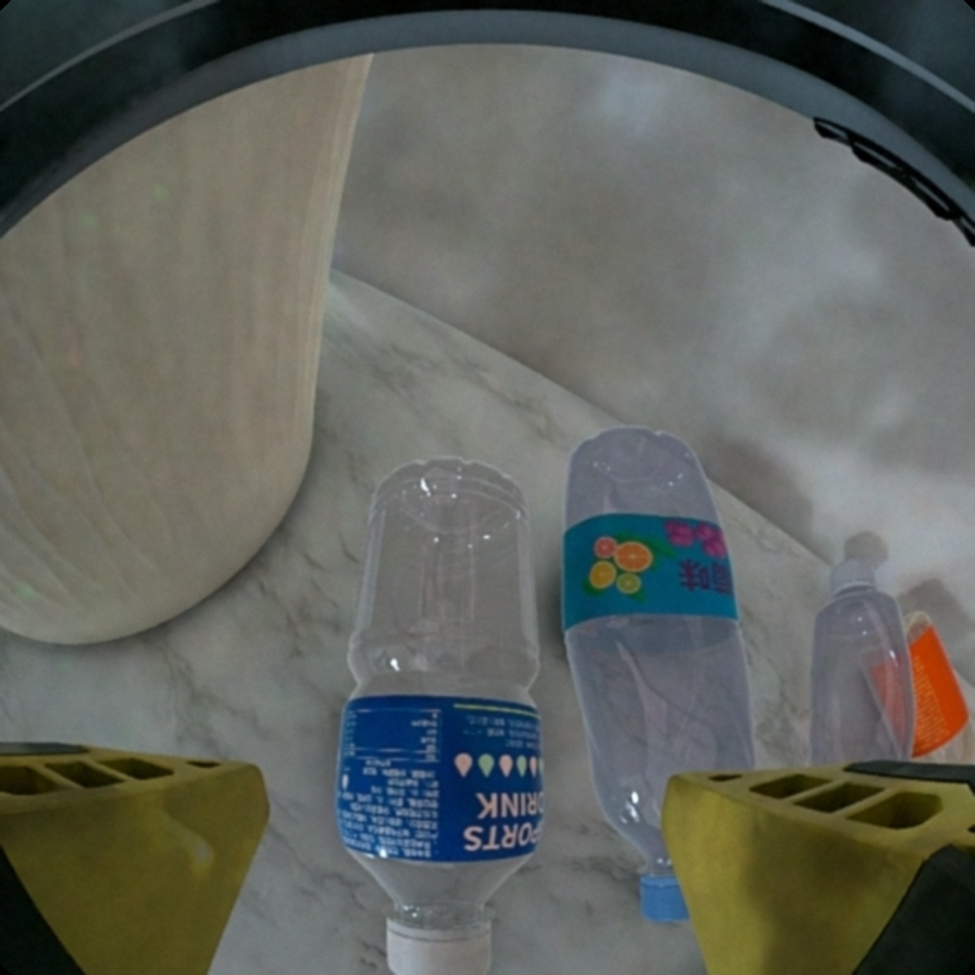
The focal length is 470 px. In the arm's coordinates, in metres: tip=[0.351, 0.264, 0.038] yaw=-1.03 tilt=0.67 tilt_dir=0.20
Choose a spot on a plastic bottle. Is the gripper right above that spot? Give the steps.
Plastic bottle: pixel (437, 605)
Where the gripper would land: (432, 809)
Error right in the image ≈ 0.000 m
Error up in the image ≈ 0.057 m
Image right, in the arm's axes = (cos(yaw), sin(yaw)) = (cos(-1.03), sin(-1.03)) = (0.515, -0.857)
Image up, in the arm's axes = (-sin(yaw), cos(yaw)) = (0.857, 0.515)
Move = error right · image right + error up · image up = 0.000 · (0.515, -0.857) + 0.057 · (0.857, 0.515) = (0.049, 0.029) m
New position = tip + move = (0.351, 0.264) + (0.049, 0.029) = (0.400, 0.293) m
Distance to move = √(0.049² + 0.029²) = 0.057 m
Lined up (within 0.02 m)? 0.057 ≥ 0.02, so no
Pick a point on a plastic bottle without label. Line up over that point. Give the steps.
Plastic bottle without label: pixel (847, 663)
Where the gripper would land: (432, 809)
Error right in the image ≈ 0.218 m
Error up in the image ≈ 0.042 m
Image right, in the arm's axes = (cos(yaw), sin(yaw)) = (cos(-1.03), sin(-1.03)) = (0.515, -0.857)
Image up, in the arm's axes = (-sin(yaw), cos(yaw)) = (0.857, 0.515)
Move = error right · image right + error up · image up = 0.218 · (0.515, -0.857) + 0.042 · (0.857, 0.515) = (0.148, -0.165) m
New position = tip + move = (0.351, 0.264) + (0.148, -0.165) = (0.499, 0.099) m
Distance to move = √(0.148² + (-0.165)²) = 0.222 m
Lined up before moving (within 0.02 m)? 0.222 ≥ 0.02, so no
